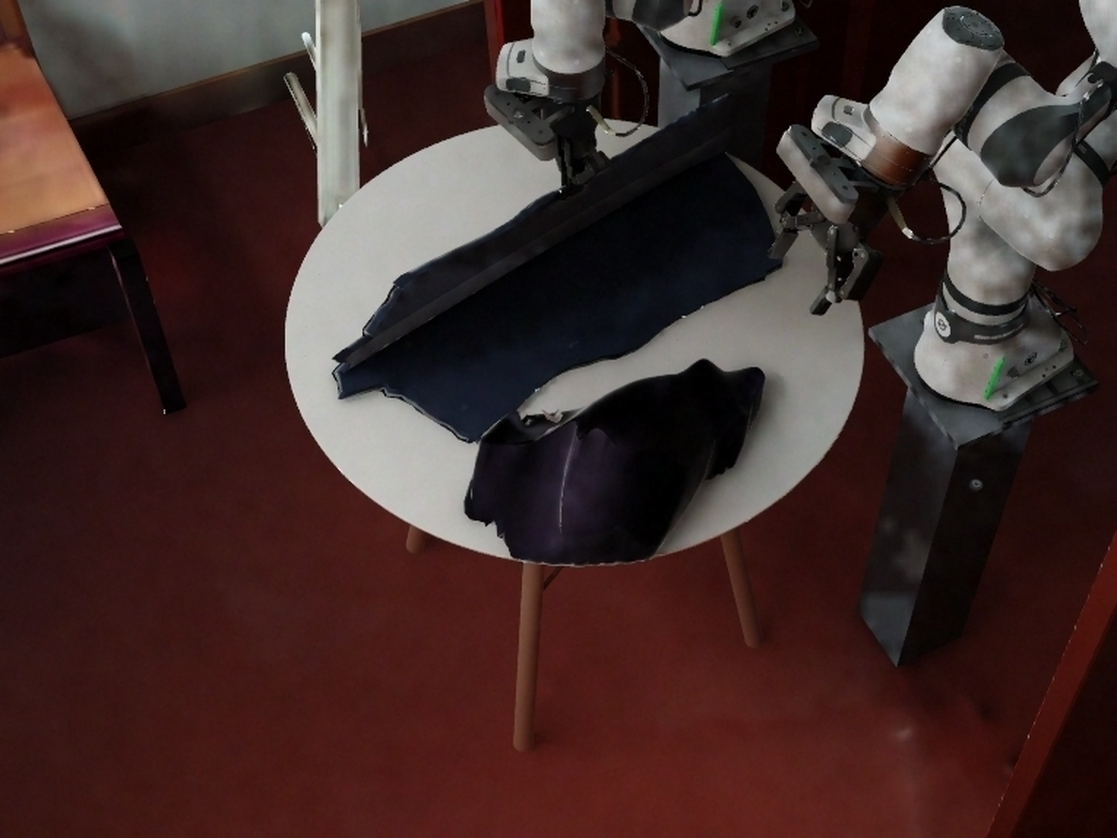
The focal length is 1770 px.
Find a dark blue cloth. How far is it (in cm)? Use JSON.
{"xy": [480, 323], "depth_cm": 244.8}
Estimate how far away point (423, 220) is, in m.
2.557
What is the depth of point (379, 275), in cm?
249.4
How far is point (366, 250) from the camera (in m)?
2.517
